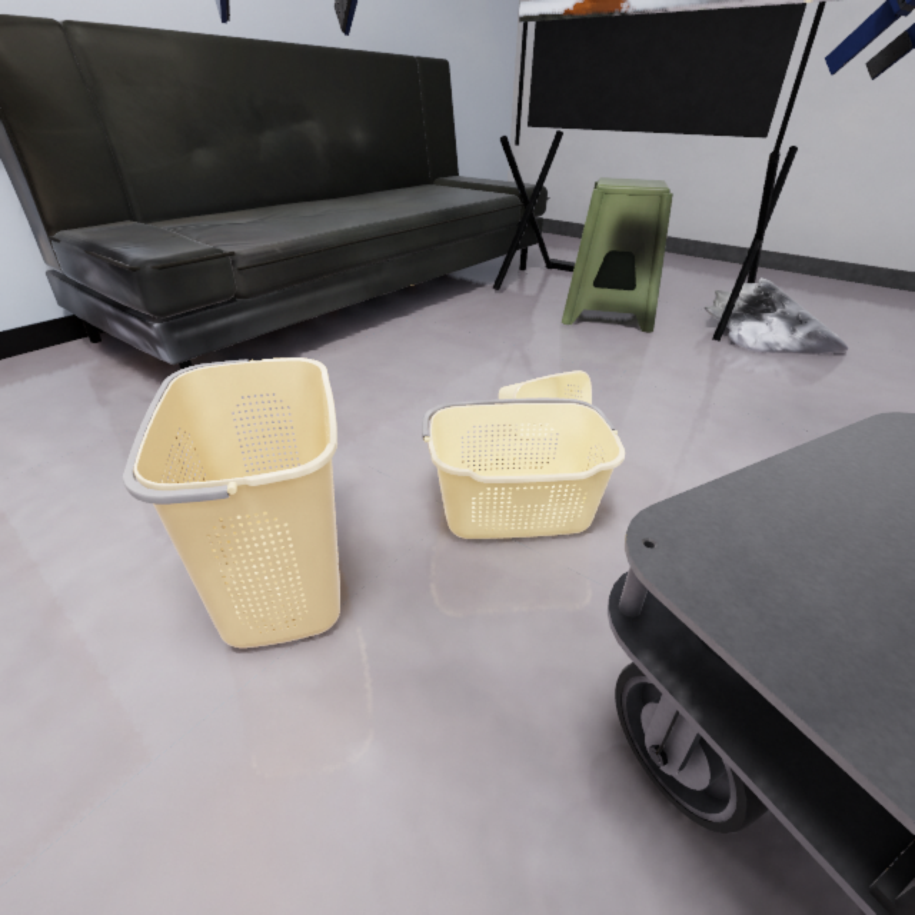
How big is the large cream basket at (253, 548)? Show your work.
Real size ≈ 42.6 cm
Opposite edges: (228, 361), (233, 646)
Size in pixels = sqrt((233 - 228)^2 + (646 - 361)^2) = 285 px
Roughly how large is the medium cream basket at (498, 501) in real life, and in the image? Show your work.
Real size ≈ 30.4 cm
Opposite edges: (437, 471), (620, 463)
Size in pixels = sqrt((620 - 437)^2 + (471 - 463)^2) = 183 px
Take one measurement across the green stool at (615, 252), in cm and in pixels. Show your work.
Real size ≈ 27.8 cm
Opposite edges: (579, 247), (663, 259)
Size in pixels = sqrt((663 - 579)^2 + (259 - 247)^2) = 85 px
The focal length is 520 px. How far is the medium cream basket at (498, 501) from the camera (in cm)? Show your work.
Depth = focal length * real size / size in pixels = 520 * 30.4 / 183 = 86.4 cm
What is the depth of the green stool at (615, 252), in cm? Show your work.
Depth = focal length * real size / size in pixels = 520 * 27.8 / 85 = 170.1 cm
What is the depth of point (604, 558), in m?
0.939
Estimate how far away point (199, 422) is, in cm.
82.6
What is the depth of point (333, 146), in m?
2.006
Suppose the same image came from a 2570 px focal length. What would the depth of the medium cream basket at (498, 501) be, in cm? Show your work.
Depth = focal length * real size / size in pixels = 2570 * 30.4 / 183 = 426.9 cm
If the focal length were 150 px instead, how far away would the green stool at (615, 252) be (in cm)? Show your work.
Depth = focal length * real size / size in pixels = 150 * 27.8 / 85 = 49.1 cm
